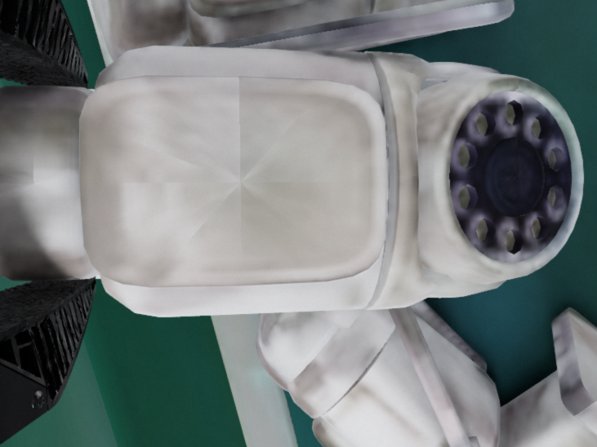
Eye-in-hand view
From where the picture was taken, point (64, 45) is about 16.1 cm away.
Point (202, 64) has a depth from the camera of 15.5 cm.
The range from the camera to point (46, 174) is 14.1 cm.
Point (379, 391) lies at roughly 27.8 cm from the camera.
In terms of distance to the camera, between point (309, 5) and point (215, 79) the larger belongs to point (309, 5).
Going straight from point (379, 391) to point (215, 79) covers 19.6 cm.
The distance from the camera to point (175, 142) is 13.1 cm.
